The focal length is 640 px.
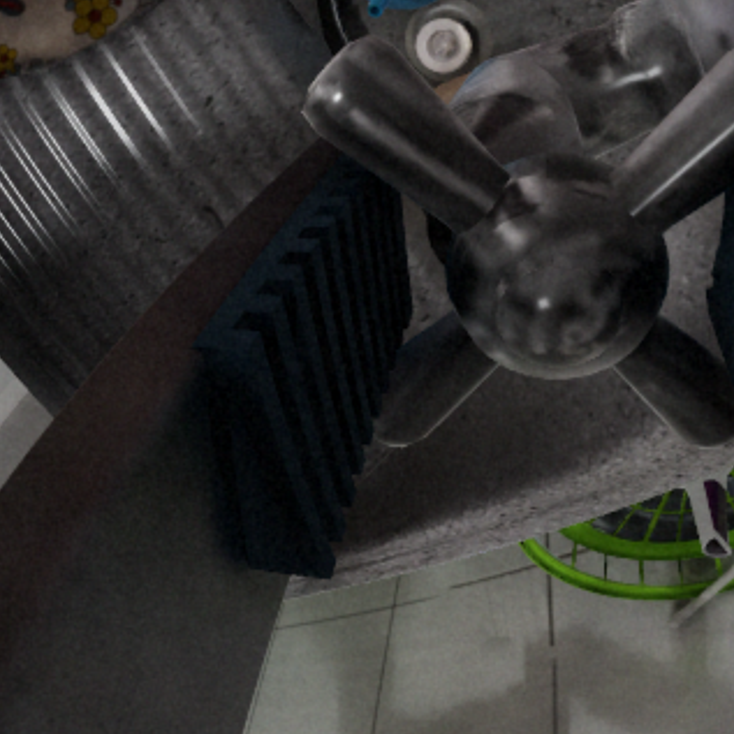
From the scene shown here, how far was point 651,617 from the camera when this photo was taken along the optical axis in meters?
0.802

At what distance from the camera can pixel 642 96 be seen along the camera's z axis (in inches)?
3.67

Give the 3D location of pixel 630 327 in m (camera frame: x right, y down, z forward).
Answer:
(0.025, -0.003, 0.057)

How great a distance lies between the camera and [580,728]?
0.756 meters

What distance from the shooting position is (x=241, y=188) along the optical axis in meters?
0.372

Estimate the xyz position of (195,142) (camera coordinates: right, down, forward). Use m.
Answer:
(-0.107, -0.126, 0.358)

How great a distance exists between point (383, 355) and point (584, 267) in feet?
0.080

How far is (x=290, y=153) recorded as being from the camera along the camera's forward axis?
0.370 m

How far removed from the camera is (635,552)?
79.0 centimetres

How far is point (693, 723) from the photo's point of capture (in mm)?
648

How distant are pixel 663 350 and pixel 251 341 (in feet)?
0.147

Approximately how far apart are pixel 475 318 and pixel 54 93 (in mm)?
369

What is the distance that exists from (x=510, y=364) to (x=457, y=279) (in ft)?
0.036

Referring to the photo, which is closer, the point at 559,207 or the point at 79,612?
the point at 79,612

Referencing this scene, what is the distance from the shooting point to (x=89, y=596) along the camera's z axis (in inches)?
1.12
